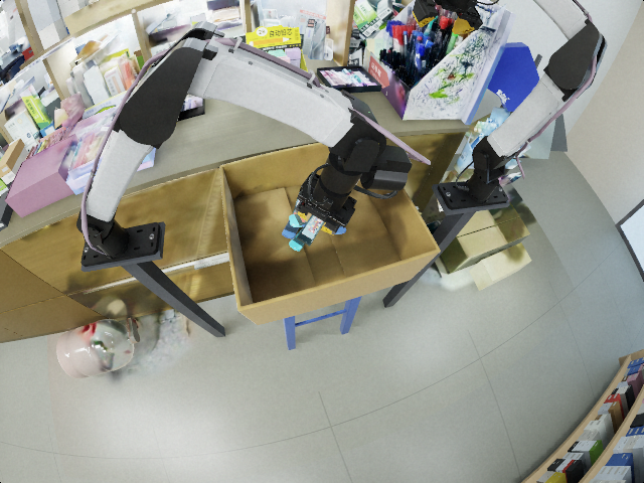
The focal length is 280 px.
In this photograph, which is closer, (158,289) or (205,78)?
(205,78)

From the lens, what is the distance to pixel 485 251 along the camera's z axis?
1245 mm

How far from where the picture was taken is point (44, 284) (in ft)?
2.191

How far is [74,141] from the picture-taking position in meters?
0.534

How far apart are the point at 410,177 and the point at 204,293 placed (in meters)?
0.970

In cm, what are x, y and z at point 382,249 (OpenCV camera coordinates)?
(14.5, 1.8, 65.0)

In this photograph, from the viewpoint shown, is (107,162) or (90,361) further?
(90,361)

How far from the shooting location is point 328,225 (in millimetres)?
482

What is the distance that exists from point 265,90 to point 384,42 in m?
0.771

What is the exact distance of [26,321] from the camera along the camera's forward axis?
801mm

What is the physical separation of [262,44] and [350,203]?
59.0 cm

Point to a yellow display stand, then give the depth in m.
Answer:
(289, 36), 0.669 m

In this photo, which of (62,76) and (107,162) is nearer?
(107,162)

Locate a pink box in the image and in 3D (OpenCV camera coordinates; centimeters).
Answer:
(37,192), at (-77.5, -13.3, 46.0)

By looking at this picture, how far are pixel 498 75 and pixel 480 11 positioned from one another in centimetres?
25.7

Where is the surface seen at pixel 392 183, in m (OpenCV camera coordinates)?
(0.108, -0.088, 0.408)

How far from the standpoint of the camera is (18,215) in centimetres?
48.4

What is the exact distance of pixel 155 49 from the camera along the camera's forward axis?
602 mm

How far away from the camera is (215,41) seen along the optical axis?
206 mm

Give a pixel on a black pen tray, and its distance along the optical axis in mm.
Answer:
(375,86), 779 mm
